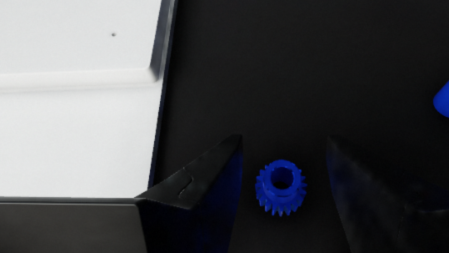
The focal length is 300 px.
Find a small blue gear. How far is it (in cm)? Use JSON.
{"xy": [266, 194], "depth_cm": 12.6}
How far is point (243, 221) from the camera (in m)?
0.132
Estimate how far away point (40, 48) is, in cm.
15.8
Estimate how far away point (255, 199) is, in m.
0.137
